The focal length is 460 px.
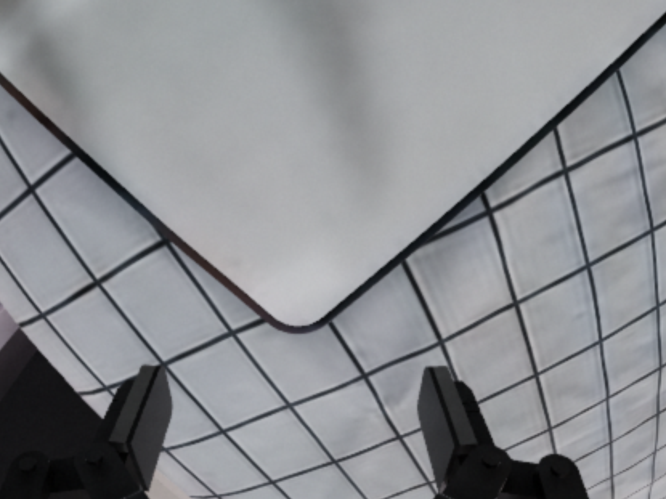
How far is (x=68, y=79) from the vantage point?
13.3 cm

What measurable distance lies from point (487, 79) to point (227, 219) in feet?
0.337

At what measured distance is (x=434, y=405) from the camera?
0.433 feet

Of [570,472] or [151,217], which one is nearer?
[570,472]

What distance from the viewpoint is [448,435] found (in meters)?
0.116

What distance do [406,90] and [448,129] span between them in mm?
20

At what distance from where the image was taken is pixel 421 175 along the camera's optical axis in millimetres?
157

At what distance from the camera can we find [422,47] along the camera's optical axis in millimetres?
139

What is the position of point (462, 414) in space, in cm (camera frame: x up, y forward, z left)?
(-4.6, 12.1, -3.7)

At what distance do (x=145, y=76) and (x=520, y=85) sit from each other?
0.418 ft

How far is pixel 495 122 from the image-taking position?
0.493ft

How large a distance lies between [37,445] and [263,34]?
39.0 centimetres

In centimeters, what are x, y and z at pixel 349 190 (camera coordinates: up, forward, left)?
(2.0, 15.7, -0.6)

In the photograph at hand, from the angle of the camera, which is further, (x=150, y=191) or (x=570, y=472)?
(x=150, y=191)

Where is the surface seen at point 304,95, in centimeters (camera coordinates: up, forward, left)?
(5.0, 14.3, 0.9)

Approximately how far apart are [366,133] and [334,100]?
16mm

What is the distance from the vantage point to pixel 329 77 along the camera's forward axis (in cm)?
14.1

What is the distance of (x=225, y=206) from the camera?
157mm

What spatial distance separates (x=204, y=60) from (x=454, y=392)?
130mm

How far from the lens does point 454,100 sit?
14.6 cm
